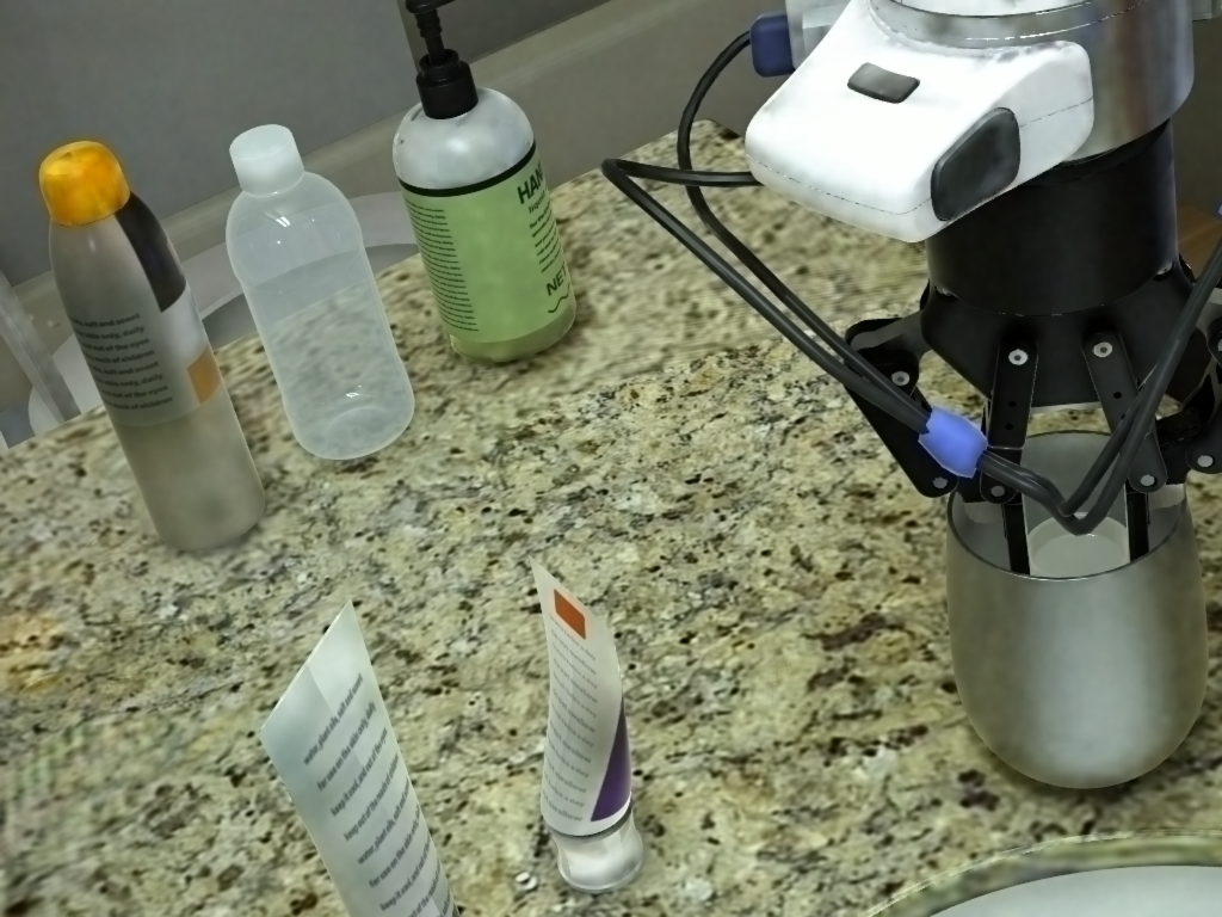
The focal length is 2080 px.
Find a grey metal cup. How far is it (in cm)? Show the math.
Location: (1055, 718)
Opposite edges: (949, 639), (1207, 639)
Size in the image = 1207 − 949 = 258 px
Physical size ≈ 8.5 cm
Depth = focal length × physical size ÷ size in the image = 2080 × 8.5 ÷ 258 = 68.5 cm
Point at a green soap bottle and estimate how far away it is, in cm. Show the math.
Location: (525, 282)
Opposite edges: (402, 195), (539, 159)
Size in the image = √((539 − 402)² + (195 − 159)²) = 142 px
Physical size ≈ 6.6 cm
Depth = focal length × physical size ÷ size in the image = 2080 × 6.6 ÷ 142 = 96.7 cm
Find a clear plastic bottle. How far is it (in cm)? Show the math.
Location: (331, 331)
Opposite edges: (260, 338), (380, 297)
Size in the image = √((380 − 260)² + (338 − 297)²) = 127 px
Physical size ≈ 5.8 cm
Depth = focal length × physical size ÷ size in the image = 2080 × 5.8 ÷ 127 = 95.0 cm
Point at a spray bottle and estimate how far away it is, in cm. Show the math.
Location: (193, 423)
Opposite edges: (100, 395), (213, 353)
Size in the image = √((213 − 100)² + (395 − 353)²) = 121 px
Physical size ≈ 5.2 cm
Depth = focal length × physical size ÷ size in the image = 2080 × 5.2 ÷ 121 = 89.4 cm
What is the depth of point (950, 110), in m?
0.544
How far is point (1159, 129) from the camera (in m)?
0.591
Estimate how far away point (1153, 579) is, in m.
0.667
